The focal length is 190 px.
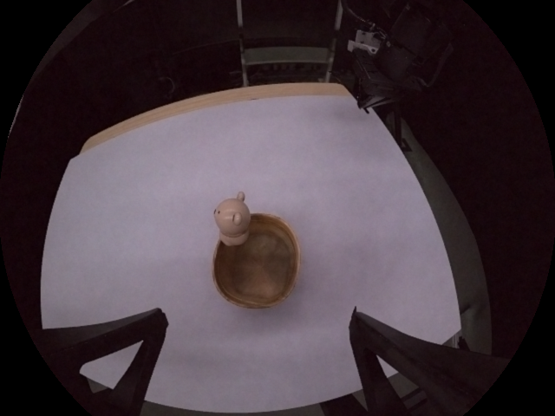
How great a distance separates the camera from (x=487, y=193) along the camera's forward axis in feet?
2.59

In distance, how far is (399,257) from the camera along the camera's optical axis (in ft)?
0.70

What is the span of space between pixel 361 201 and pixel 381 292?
12.4 cm

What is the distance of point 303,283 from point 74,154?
179.6 centimetres

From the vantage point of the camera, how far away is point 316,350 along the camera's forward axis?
0.17 metres

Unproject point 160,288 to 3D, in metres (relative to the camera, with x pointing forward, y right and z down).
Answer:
(0.194, -0.145, 0.100)

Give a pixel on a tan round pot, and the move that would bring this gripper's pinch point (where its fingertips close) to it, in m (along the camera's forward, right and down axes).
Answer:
[265,279], offset (0.118, -0.001, 0.020)

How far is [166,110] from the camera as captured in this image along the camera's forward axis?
377mm

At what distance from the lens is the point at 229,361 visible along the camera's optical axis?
16.1 centimetres

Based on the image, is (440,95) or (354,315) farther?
(440,95)

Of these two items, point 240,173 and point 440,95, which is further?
point 440,95

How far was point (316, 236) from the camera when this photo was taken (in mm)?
227

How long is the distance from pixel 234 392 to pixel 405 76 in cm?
43.2

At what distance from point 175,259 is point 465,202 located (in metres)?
1.83

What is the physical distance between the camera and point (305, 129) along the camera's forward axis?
12.06 inches

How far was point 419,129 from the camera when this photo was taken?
4.291ft

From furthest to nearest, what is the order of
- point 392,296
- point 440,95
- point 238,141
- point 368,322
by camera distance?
point 440,95 → point 238,141 → point 392,296 → point 368,322

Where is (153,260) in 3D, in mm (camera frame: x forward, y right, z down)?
(209, -163, 69)
